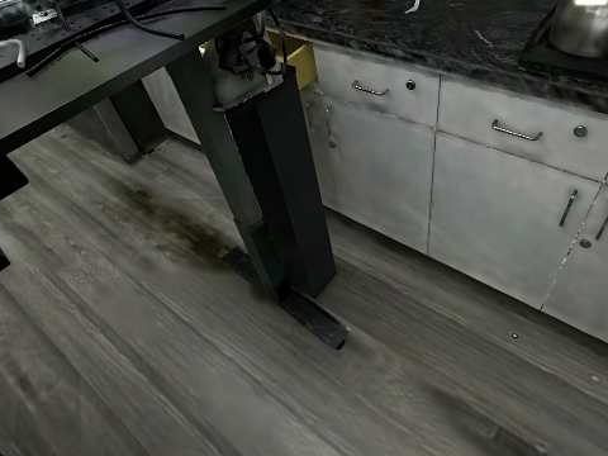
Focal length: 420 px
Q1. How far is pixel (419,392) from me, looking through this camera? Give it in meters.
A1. 1.32 meters

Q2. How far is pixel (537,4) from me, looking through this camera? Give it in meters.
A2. 1.02 meters

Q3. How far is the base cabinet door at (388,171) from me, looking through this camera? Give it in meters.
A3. 1.34 meters

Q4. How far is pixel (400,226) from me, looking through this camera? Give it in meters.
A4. 1.50 meters

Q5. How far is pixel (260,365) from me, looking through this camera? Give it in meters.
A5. 1.48 meters

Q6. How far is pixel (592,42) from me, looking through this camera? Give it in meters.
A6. 0.79 meters

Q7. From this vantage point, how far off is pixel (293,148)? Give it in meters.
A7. 1.14 meters

